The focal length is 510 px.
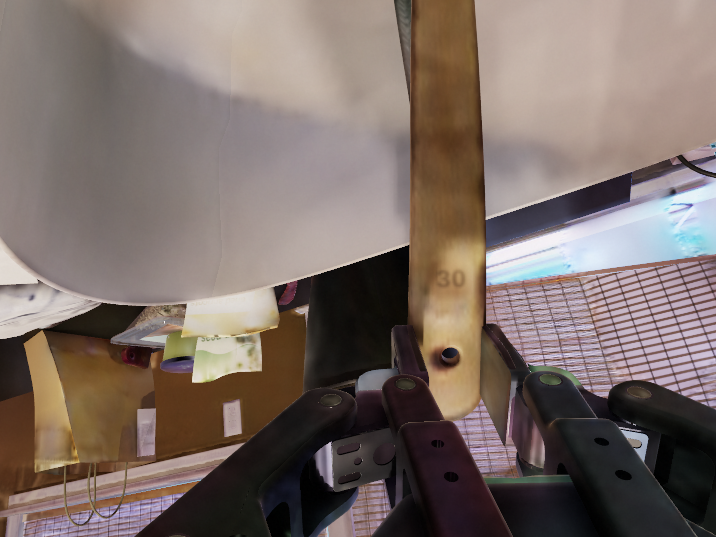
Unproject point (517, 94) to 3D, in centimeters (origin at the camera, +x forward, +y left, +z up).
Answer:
(22.2, -6.8, 7.4)

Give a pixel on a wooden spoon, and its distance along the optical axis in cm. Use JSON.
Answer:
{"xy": [433, 290], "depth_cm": 16.3}

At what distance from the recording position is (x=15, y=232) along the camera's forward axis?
133 millimetres

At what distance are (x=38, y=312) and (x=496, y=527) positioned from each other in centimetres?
91.1

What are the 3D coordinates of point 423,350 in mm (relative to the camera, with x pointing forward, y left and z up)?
(166, -21, -26)

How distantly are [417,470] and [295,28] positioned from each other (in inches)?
8.94

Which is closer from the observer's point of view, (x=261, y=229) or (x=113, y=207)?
(x=113, y=207)

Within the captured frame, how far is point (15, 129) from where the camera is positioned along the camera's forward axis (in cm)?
13.4

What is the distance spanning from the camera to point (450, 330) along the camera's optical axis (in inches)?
6.45

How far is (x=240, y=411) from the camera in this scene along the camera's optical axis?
177.2cm

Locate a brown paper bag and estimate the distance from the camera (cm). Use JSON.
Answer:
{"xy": [112, 414], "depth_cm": 105.1}

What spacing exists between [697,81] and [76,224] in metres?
0.21

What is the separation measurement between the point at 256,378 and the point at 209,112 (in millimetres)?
1659

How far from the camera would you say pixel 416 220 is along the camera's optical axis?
0.527 feet

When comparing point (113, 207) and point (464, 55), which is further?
point (113, 207)

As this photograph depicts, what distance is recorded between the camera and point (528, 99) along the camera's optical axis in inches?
8.63

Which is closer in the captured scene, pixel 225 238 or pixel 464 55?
pixel 464 55

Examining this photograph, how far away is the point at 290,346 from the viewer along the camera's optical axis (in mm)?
1777

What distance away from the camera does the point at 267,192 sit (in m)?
0.23
